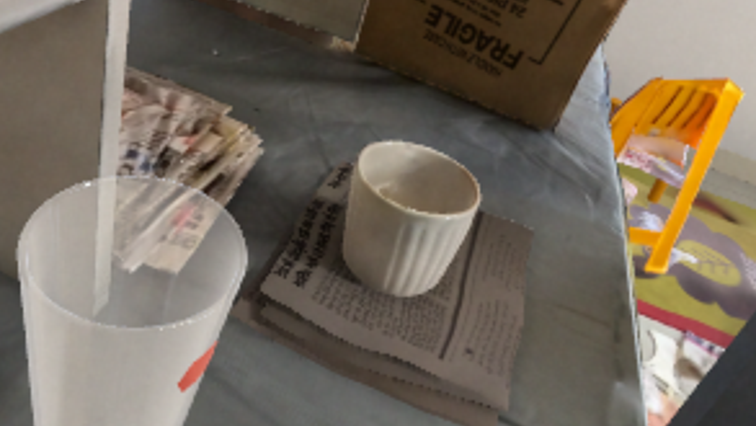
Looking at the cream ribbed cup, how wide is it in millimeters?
About 70 mm.
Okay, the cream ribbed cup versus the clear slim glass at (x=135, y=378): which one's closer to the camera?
The clear slim glass.
